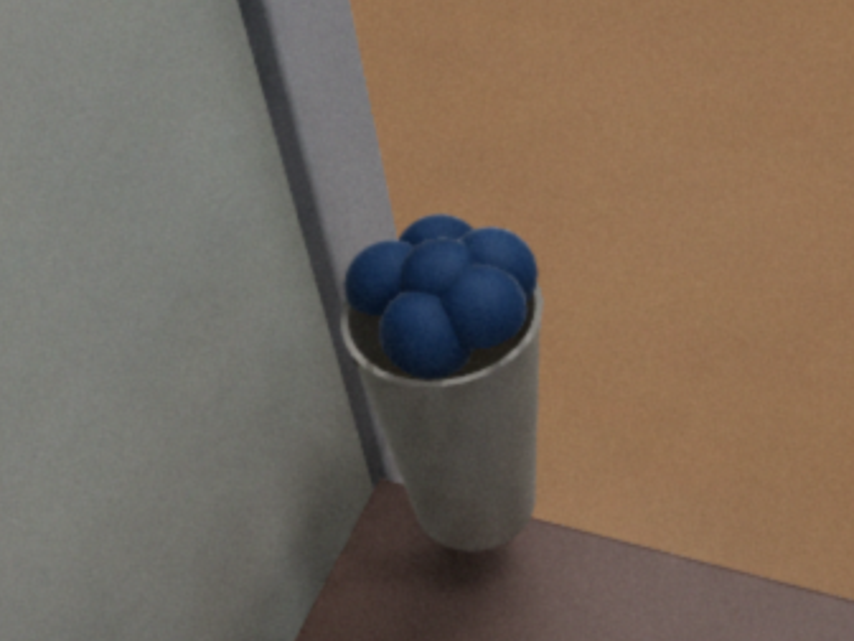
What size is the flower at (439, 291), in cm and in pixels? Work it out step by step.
Actual size ≈ 5.6 cm
Edge pixels: (378, 329), (523, 240)
Apparent size = √((523 - 378)² + (329 - 240)²) = 170 px
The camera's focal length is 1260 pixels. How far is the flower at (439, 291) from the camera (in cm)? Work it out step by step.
Depth = focal length · actual size / apparent size = 1260 · 5.6 / 170 = 41.5 cm
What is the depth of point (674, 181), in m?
1.532
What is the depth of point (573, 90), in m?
1.678
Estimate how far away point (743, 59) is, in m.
1.672
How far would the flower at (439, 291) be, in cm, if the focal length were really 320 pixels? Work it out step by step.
Depth = focal length · actual size / apparent size = 320 · 5.6 / 170 = 10.5 cm
